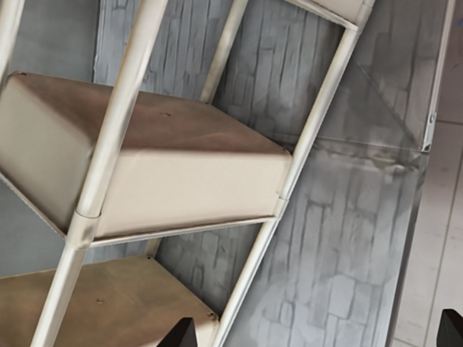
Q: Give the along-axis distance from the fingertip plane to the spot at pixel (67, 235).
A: 0.19 m.
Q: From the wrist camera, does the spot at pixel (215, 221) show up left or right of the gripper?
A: Left.
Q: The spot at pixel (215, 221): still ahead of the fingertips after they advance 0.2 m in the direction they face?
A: Yes.
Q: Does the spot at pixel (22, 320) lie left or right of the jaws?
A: Left.
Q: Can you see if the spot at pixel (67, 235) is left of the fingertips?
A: Yes.
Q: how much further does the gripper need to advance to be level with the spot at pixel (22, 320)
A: 0.24 m.
